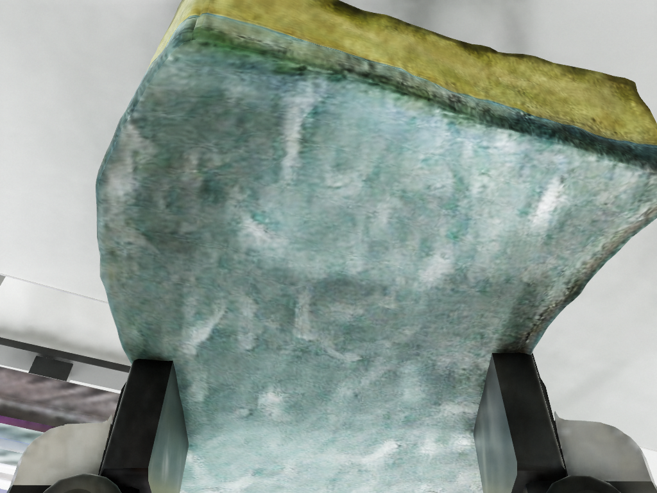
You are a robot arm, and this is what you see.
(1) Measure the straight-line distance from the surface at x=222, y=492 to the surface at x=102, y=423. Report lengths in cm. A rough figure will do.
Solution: 4
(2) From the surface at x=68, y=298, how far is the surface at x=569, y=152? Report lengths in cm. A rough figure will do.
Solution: 144
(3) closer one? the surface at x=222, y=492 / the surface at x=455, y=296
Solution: surface at x=455, y=296
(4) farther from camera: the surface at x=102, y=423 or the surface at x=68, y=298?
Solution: surface at x=68, y=298
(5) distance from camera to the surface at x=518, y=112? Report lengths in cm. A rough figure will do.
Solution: 9
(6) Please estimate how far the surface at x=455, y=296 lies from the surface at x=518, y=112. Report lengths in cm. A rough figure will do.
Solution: 3
